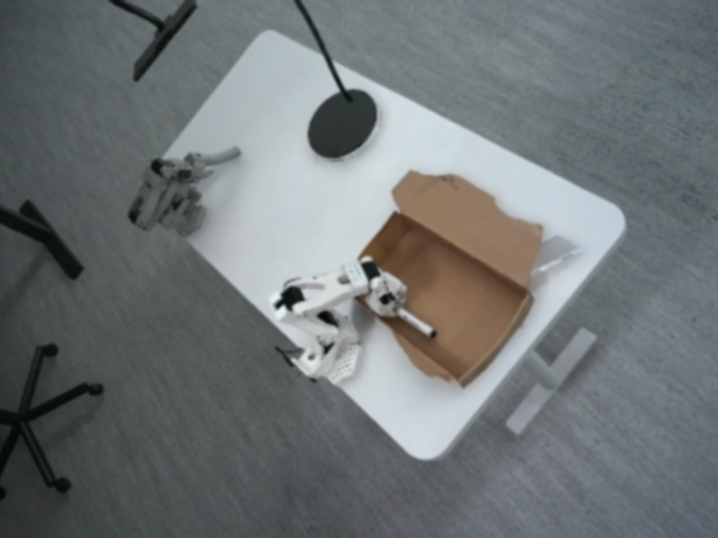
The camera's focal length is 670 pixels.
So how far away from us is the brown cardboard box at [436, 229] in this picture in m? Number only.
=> 1.23
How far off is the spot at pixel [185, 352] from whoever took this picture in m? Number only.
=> 2.49
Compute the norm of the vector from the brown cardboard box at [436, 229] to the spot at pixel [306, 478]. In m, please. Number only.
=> 1.14
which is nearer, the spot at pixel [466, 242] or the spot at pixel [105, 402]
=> spot at pixel [466, 242]
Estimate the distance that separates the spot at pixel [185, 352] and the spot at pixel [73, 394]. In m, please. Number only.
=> 0.48
